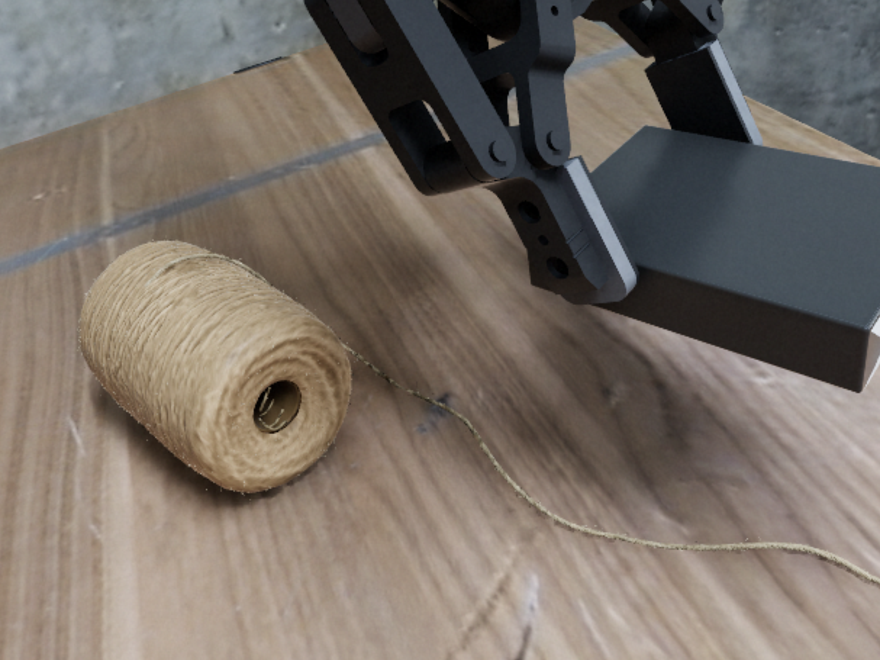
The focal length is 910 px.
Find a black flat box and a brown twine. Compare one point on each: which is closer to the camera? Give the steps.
Black flat box: at (770, 258), depth ≈ 21.7 cm
Brown twine: at (167, 364), depth ≈ 32.2 cm
Depths: 21.7 < 32.2
Closer to the camera: black flat box
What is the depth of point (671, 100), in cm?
27.5
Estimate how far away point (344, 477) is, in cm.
34.2
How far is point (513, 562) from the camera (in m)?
0.293
